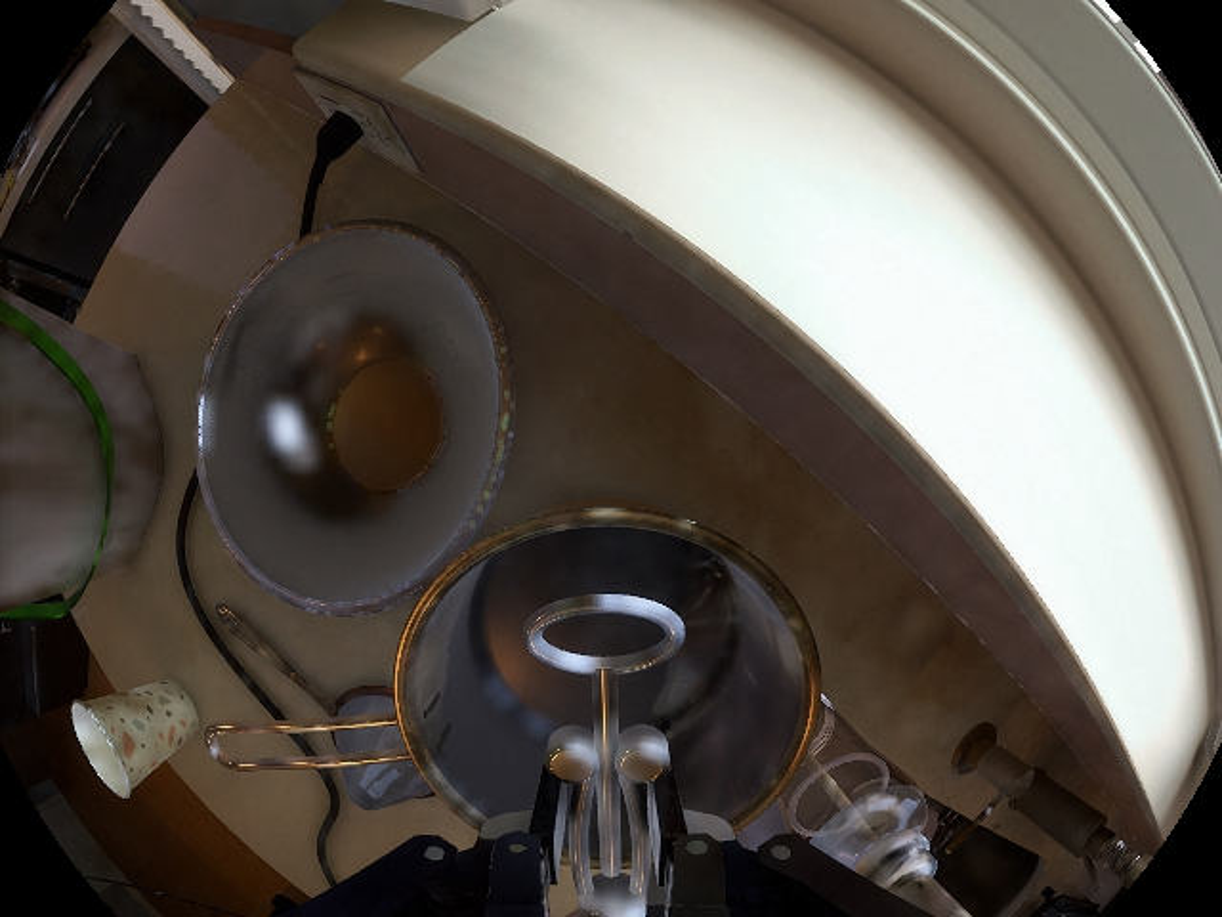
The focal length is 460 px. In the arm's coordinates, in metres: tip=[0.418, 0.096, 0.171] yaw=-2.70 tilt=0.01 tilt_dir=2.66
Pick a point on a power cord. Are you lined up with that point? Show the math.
Power cord: pixel (224, 650)
Spot straight below the gripper: (608, 642)
Gap right in the picture ≈ -0.303 m
Gap up in the picture ≈ -0.044 m
Picture right, in the arm's axes = (cos(yaw), sin(yaw)) = (cos(-2.70), sin(-2.70)) = (-0.904, -0.427)
Picture up, in the arm's axes = (-sin(yaw), cos(yaw)) = (0.427, -0.904)
Move = gap right · picture right + gap up · picture up = -0.303 · (-0.904, -0.427) + (-0.044) · (0.427, -0.904) = (0.255, 0.169) m
New position = tip + move = (0.418, 0.096) + (0.255, 0.169) = (0.673, 0.265) m
Distance to move = √(0.255² + 0.169²) = 0.306 m
Lined up (within 0.02 m)? 0.306 ≥ 0.02, so no
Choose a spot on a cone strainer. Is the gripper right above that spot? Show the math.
Cone strainer: pixel (354, 707)
Spot straight below the gripper: (608, 642)
Gap right in the picture ≈ -0.166 m
Gap up in the picture ≈ -0.056 m
Picture right, in the arm's axes = (cos(yaw), sin(yaw)) = (cos(-2.70), sin(-2.70)) = (-0.904, -0.427)
Picture up, in the arm's axes = (-sin(yaw), cos(yaw)) = (0.427, -0.904)
Move = gap right · picture right + gap up · picture up = -0.166 · (-0.904, -0.427) + (-0.056) · (0.427, -0.904) = (0.126, 0.122) m
New position = tip + move = (0.418, 0.096) + (0.126, 0.122) = (0.544, 0.218) m
Distance to move = √(0.126² + 0.122²) = 0.175 m
Lined up (within 0.02 m)? 0.175 ≥ 0.02, so no
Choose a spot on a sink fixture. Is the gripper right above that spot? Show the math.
Sink fixture: pixel (974, 744)
Spot straight below the gripper: (608, 642)
Gap right in the picture ≈ 0.310 m
Gap up in the picture ≈ -0.135 m
Picture right, in the arm's axes = (cos(yaw), sin(yaw)) = (cos(-2.70), sin(-2.70)) = (-0.904, -0.427)
Picture up, in the arm's axes = (-sin(yaw), cos(yaw)) = (0.427, -0.904)
Move = gap right · picture right + gap up · picture up = 0.310 · (-0.904, -0.427) + (-0.135) · (0.427, -0.904) = (-0.338, -0.010) m
New position = tip + move = (0.418, 0.096) + (-0.338, -0.010) = (0.080, 0.086) m
Distance to move = √((-0.338)² + (-0.010)²) = 0.338 m
Lined up (within 0.02 m)? 0.338 ≥ 0.02, so no
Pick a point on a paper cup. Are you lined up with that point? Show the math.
Paper cup: pixel (157, 713)
Spot straight below the gripper: (608, 642)
Gap right in the picture ≈ -0.381 m
Gap up in the picture ≈ -0.108 m
Picture right, in the arm's axes = (cos(yaw), sin(yaw)) = (cos(-2.70), sin(-2.70)) = (-0.904, -0.427)
Picture up, in the arm's axes = (-sin(yaw), cos(yaw)) = (0.427, -0.904)
Move = gap right · picture right + gap up · picture up = -0.381 · (-0.904, -0.427) + (-0.108) · (0.427, -0.904) = (0.298, 0.260) m
New position = tip + move = (0.418, 0.096) + (0.298, 0.260) = (0.716, 0.356) m
Distance to move = √(0.298² + 0.260²) = 0.395 m
Lined up (within 0.02 m)? 0.395 ≥ 0.02, so no
